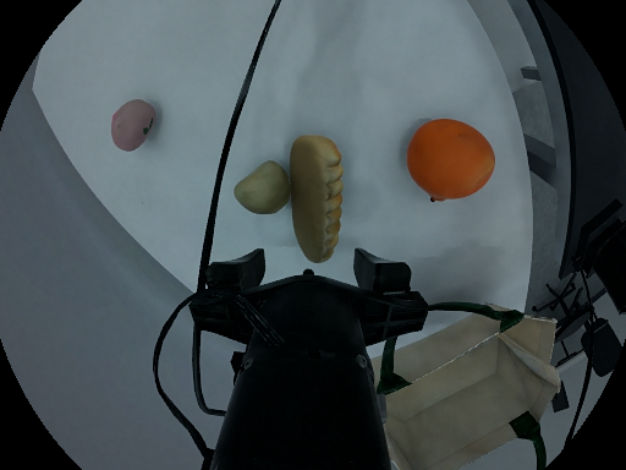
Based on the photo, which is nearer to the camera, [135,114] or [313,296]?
[313,296]

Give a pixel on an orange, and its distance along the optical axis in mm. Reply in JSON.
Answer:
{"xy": [452, 143], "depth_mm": 154}

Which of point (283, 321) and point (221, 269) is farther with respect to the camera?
point (221, 269)

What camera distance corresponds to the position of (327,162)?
0.637ft

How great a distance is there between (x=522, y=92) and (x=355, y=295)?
1.29 meters

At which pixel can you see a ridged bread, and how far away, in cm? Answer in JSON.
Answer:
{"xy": [314, 186], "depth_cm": 20.6}

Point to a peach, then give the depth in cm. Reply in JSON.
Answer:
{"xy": [127, 119], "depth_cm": 17.3}

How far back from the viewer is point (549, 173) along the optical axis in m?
0.18

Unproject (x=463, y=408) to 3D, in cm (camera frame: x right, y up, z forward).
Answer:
(23.2, -26.6, 22.1)

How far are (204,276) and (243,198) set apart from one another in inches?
4.24

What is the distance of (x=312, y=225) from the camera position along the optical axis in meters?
0.23

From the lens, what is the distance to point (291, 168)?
0.23 meters

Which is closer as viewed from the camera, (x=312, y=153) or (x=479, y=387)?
(x=312, y=153)

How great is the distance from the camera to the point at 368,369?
0.07 metres

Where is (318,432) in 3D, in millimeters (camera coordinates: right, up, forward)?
(1, -48, 41)

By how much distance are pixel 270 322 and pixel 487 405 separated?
37.1 centimetres

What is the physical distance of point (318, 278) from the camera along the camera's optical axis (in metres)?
0.11

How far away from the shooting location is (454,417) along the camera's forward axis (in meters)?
0.21

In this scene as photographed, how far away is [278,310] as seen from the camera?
0.10 m

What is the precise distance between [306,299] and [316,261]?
0.532 feet
